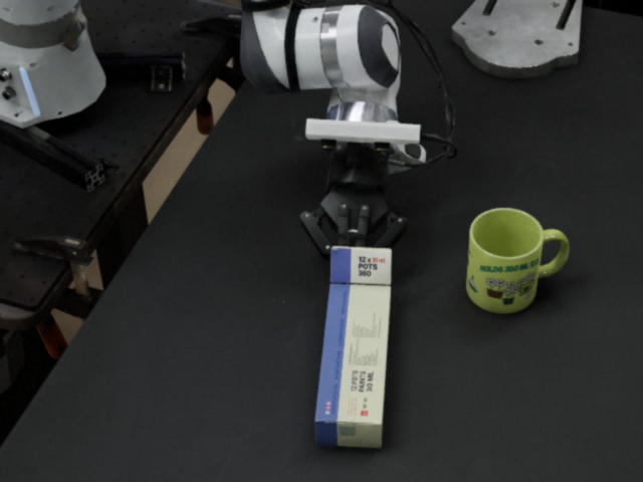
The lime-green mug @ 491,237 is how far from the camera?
~1.6 m

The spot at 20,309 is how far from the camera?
~1.6 m

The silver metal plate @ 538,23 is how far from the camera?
~2.0 m

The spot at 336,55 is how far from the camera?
~1.5 m

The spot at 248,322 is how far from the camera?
~1.6 m

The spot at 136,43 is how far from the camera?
~1.9 m

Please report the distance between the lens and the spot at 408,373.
~1.5 m

